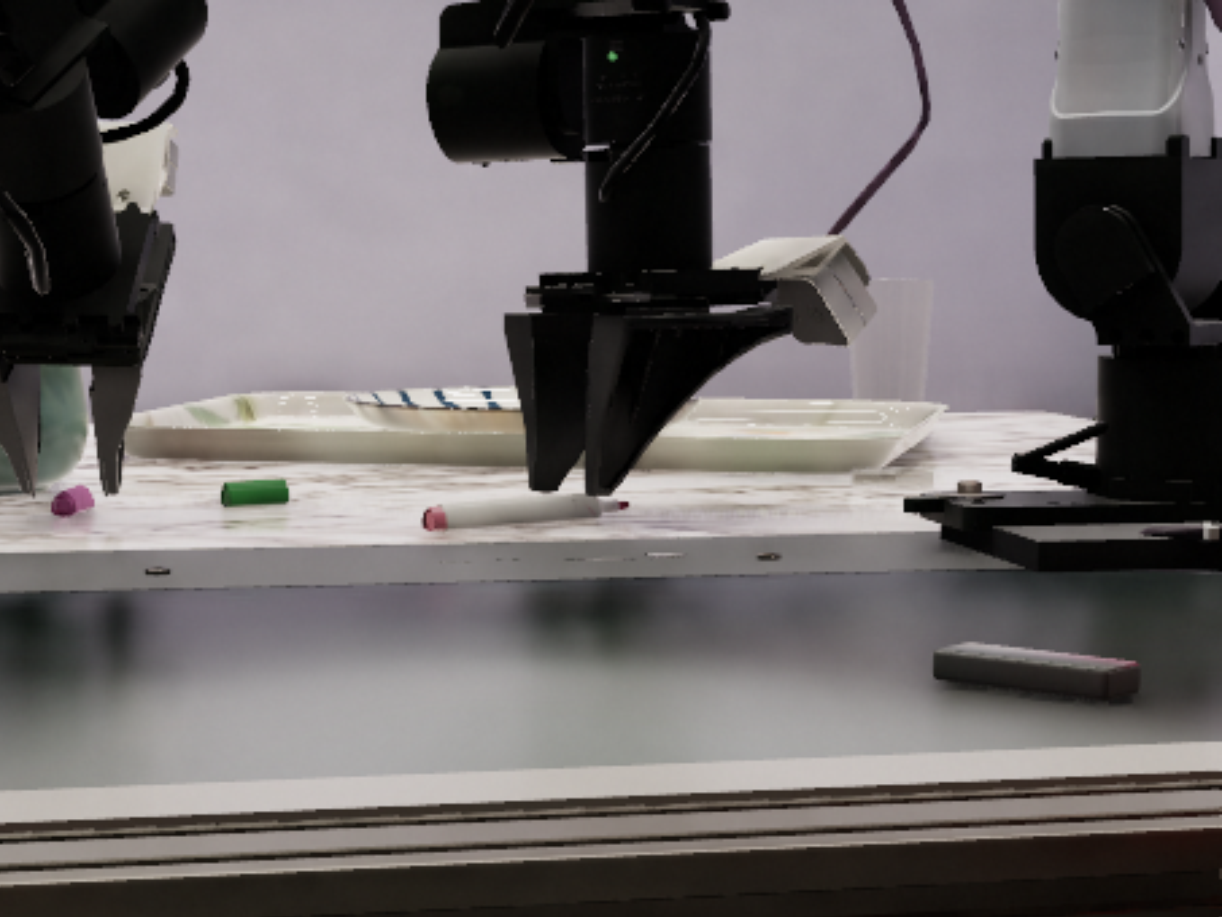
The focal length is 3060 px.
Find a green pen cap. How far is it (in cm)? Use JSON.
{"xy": [246, 489], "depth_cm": 143.5}
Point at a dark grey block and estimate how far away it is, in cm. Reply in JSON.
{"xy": [1004, 670], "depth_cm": 88.7}
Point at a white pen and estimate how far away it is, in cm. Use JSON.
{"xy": [435, 519], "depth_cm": 132.0}
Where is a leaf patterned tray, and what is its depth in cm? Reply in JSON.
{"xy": [316, 438], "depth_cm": 165.5}
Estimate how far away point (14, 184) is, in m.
1.298
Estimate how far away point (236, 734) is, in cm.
81.7
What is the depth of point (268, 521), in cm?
137.4
